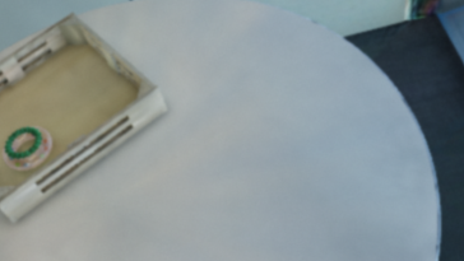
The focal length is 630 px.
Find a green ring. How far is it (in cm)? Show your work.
Position in the image: (27, 153)
Opposite edges: (5, 152), (41, 133)
Size in pixels = √((41 - 5)² + (152 - 133)²) = 41 px
Real size ≈ 6.4 cm
Depth = focal length × real size / size in pixels = 630 × 6.4 / 41 = 98.3 cm
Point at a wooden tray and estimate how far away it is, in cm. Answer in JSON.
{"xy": [86, 83], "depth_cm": 109.5}
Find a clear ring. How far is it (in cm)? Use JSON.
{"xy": [19, 164], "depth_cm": 99.7}
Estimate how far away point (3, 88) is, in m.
1.140
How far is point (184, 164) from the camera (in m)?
0.942
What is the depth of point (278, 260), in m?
0.812
